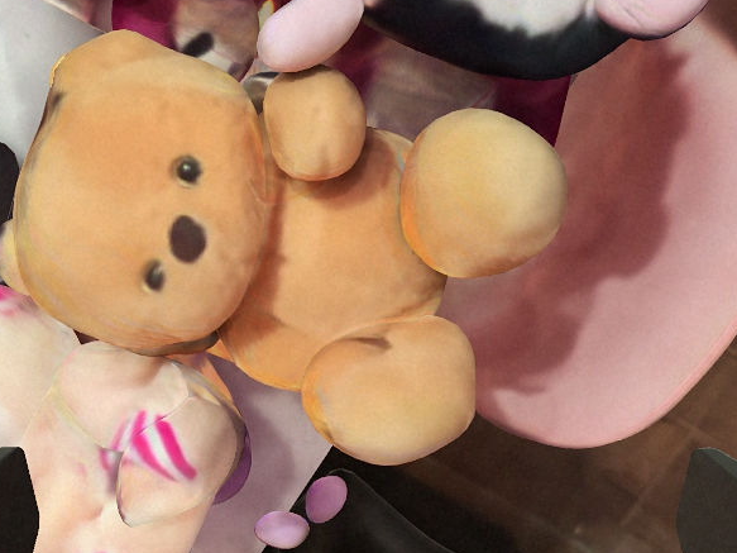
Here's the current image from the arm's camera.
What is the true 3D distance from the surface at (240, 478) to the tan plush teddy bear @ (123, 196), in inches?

10.3 inches

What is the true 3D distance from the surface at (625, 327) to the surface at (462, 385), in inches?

9.5 inches

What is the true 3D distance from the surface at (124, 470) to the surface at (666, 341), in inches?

13.4 inches

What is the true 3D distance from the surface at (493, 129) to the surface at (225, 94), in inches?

4.4 inches

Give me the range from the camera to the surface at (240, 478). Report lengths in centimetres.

53.5 centimetres

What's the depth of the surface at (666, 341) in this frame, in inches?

20.9 inches

